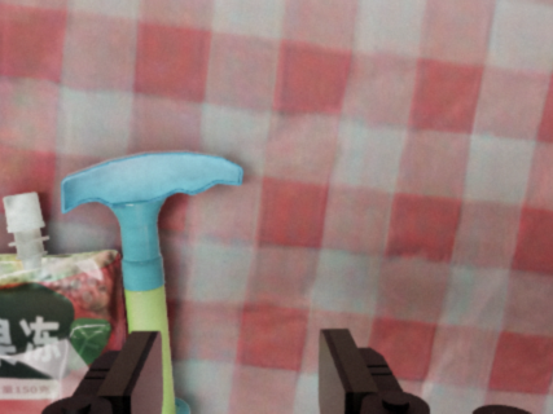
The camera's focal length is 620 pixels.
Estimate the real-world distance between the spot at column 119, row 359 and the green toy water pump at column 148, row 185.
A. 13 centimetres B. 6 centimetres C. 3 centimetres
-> A
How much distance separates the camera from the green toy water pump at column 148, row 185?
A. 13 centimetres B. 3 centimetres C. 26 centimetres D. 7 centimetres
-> C
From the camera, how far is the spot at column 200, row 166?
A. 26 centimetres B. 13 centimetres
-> A
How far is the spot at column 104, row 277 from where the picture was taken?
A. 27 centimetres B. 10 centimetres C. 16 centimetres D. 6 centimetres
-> A
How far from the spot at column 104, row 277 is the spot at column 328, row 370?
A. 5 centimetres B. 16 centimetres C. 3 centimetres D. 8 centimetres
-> B
